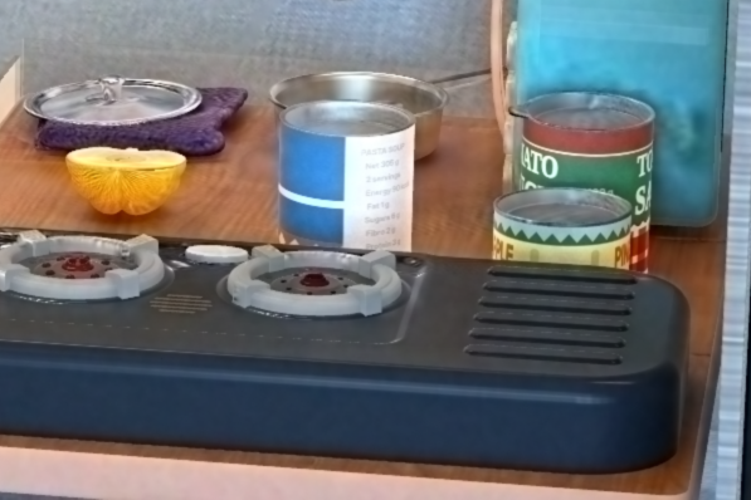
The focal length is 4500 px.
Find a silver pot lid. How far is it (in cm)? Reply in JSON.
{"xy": [118, 101], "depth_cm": 248.9}
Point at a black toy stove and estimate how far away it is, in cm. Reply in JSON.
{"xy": [15, 310], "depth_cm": 204.3}
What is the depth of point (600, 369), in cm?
197.1
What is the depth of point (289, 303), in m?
2.04
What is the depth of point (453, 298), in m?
2.07
